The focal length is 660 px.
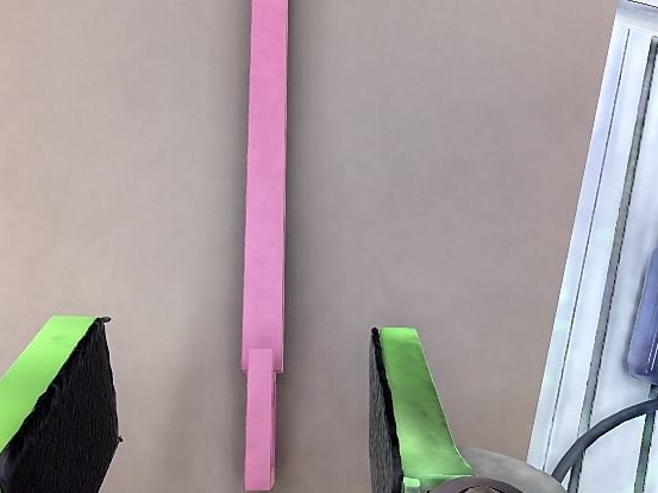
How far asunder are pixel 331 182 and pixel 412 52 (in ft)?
0.16

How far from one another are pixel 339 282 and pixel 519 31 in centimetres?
9.4

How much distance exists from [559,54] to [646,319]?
0.17 metres

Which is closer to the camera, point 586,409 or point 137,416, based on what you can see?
point 137,416

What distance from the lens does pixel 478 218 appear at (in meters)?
0.18

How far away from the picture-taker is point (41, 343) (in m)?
0.09

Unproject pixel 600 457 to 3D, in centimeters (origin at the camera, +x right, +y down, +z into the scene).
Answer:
(12.9, 10.0, 31.5)

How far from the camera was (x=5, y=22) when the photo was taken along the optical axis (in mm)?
195

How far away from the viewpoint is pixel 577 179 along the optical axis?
18.8cm

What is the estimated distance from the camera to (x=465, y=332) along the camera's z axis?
0.18m

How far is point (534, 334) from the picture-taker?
0.18 meters

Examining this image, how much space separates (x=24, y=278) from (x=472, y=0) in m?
0.15

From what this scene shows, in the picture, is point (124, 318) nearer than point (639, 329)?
Yes

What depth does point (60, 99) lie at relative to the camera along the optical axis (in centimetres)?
18.9

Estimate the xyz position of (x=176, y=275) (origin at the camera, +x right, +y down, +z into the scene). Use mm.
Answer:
(-42, 8, 178)

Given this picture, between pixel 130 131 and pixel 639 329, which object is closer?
pixel 130 131

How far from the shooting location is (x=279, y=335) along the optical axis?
0.530 feet
